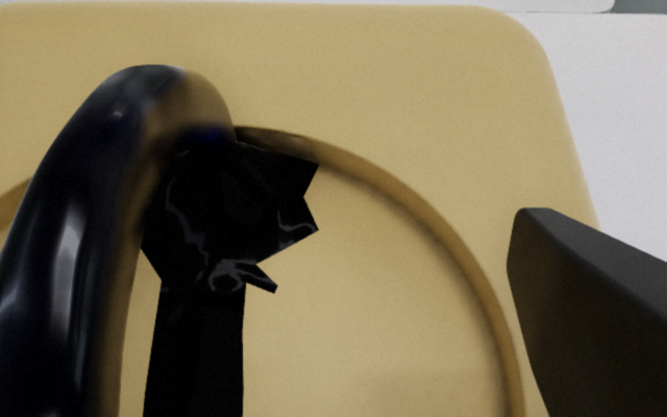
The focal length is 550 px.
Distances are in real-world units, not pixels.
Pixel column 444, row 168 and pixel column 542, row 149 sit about 2.4 cm from each other.
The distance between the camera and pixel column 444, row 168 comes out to 11.8 cm.
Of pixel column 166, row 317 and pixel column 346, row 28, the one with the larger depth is pixel column 346, row 28.
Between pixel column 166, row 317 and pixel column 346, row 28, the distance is 8.4 cm.
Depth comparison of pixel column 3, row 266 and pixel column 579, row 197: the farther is pixel column 579, row 197.
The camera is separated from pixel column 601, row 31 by 43.5 cm.
